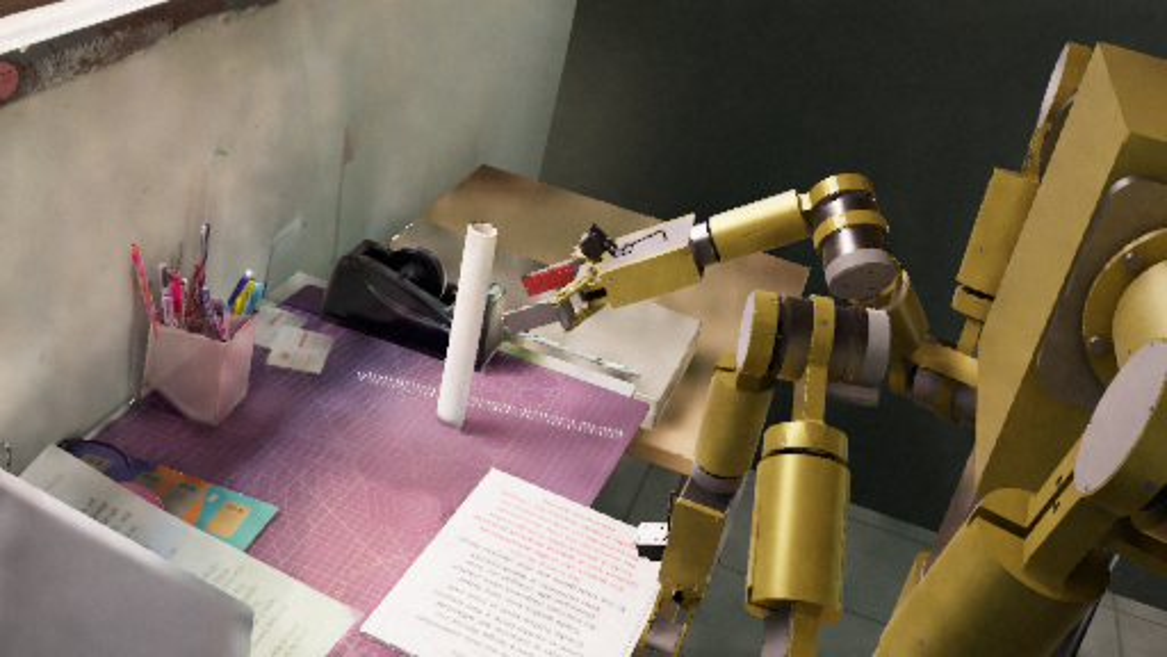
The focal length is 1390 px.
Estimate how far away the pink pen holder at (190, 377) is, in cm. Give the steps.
Actual size: about 10.3 cm
Opposite edges: (146, 353), (247, 369)
Apparent size = sqrt((247 - 146)^2 + (369 - 353)^2) = 102 px
Depth = focal length * actual size / apparent size = 1390 * 10.3 / 102 = 140.4 cm
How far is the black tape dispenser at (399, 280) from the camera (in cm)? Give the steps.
Actual size: about 11.6 cm
Opposite edges: (380, 339), (412, 244)
Apparent size = sqrt((412 - 380)^2 + (339 - 244)^2) = 100 px
Depth = focal length * actual size / apparent size = 1390 * 11.6 / 100 = 161.2 cm
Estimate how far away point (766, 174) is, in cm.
274.4
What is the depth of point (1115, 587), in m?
2.884
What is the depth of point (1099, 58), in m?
1.133
